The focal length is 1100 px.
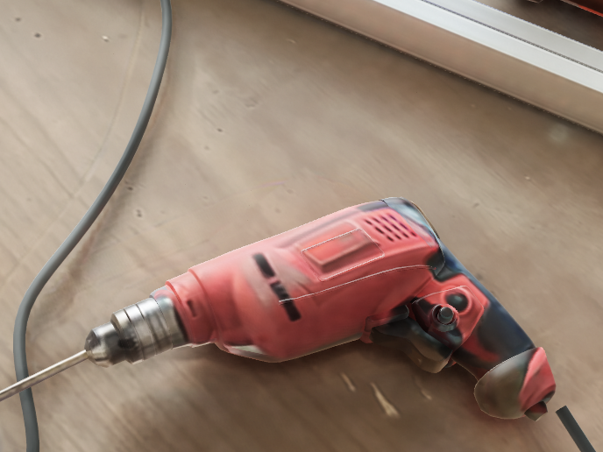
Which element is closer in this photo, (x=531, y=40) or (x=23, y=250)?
(x=23, y=250)

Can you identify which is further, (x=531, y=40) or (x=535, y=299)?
(x=531, y=40)

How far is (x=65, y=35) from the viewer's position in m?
0.856

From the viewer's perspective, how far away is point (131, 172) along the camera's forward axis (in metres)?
0.793

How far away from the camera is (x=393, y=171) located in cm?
81.0

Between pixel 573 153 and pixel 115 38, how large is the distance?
1.192ft

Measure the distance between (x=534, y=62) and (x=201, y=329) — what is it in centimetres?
32.7

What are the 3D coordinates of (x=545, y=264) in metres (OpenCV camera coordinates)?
(0.172, 0.028, 0.776)

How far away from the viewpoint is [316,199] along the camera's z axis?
2.598 ft

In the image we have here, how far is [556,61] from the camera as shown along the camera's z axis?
2.687ft

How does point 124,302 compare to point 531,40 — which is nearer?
point 124,302

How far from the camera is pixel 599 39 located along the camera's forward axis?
2.928ft

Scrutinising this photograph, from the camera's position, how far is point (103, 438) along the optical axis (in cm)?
68.7

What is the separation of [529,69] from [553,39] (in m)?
0.033

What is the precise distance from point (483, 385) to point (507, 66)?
0.268 metres

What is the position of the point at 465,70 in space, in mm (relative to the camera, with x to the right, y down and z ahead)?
(127, -121, 852)

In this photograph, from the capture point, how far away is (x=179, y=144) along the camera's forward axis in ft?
2.653
